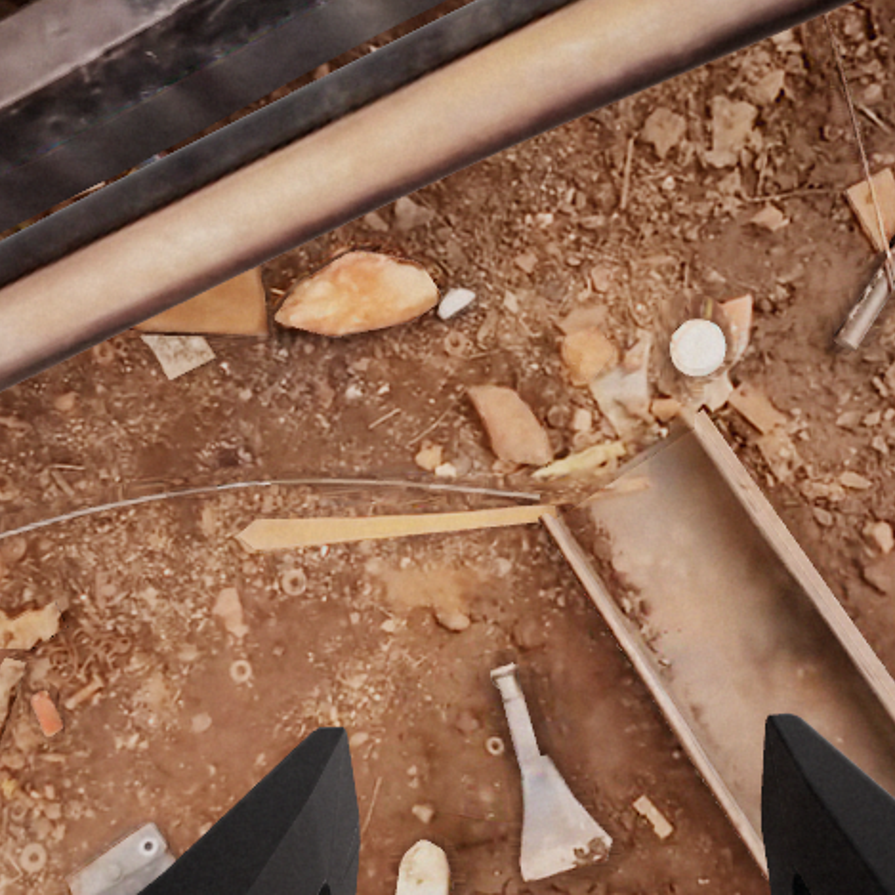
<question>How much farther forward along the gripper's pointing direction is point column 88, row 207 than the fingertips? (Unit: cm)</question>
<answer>around 16 centimetres</answer>
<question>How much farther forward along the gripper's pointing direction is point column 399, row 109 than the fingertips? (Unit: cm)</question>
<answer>around 15 centimetres</answer>
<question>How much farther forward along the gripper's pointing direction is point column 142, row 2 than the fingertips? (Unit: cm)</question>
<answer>around 21 centimetres</answer>
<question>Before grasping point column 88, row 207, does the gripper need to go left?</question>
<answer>yes</answer>
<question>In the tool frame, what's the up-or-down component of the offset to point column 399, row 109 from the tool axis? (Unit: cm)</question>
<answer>up: 4 centimetres</answer>
